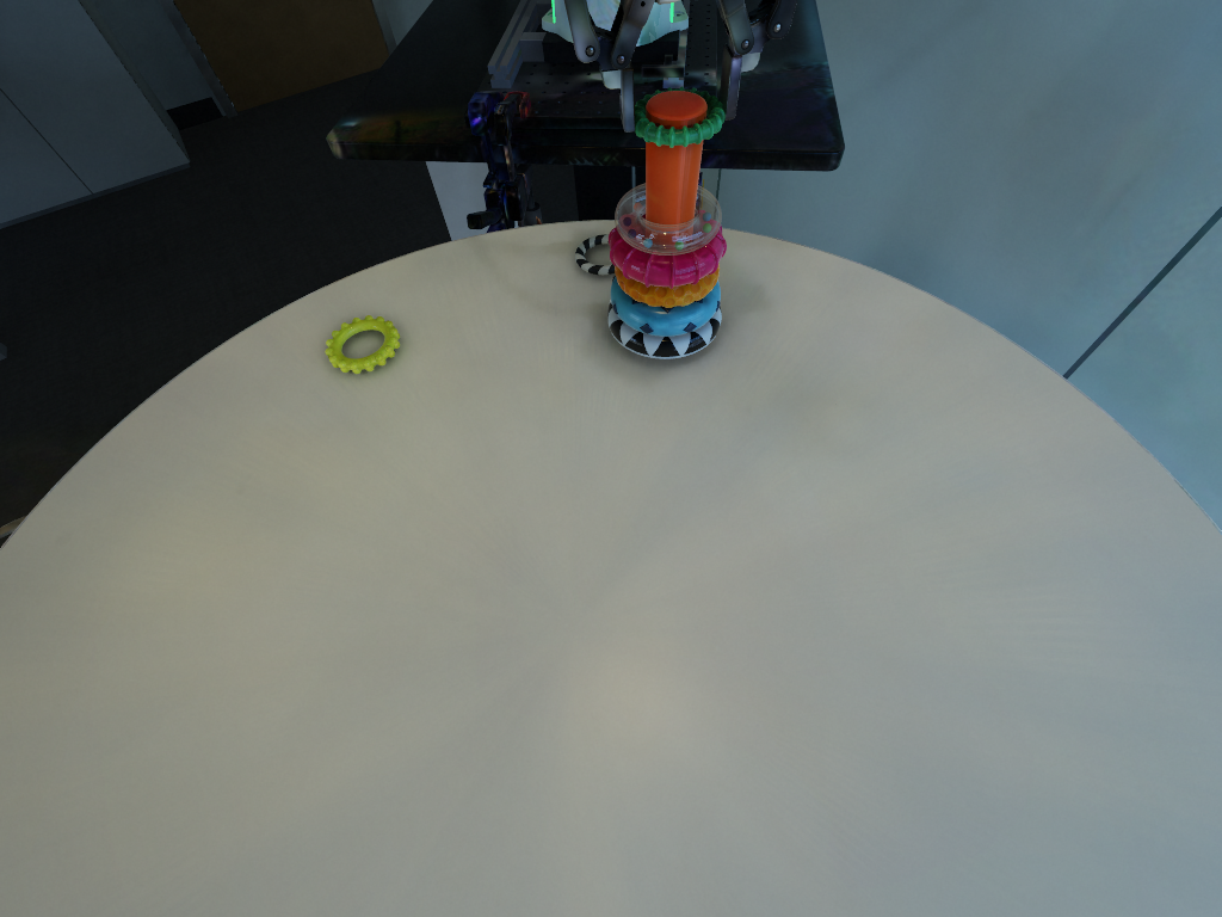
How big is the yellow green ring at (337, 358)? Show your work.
True size: about 6.5 cm
Opposite edges: (329, 361), (394, 328)
Apparent size = sqrt((394 - 329)^2 + (361 - 328)^2) = 73 px
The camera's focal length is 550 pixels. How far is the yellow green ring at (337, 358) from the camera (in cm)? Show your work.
Depth = focal length * true size / apparent size = 550 * 6.5 / 73 = 49.0 cm
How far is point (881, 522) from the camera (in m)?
0.403
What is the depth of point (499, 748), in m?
0.335
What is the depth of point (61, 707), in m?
0.361
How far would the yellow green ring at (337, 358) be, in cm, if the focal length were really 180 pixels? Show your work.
Depth = focal length * true size / apparent size = 180 * 6.5 / 73 = 16.0 cm
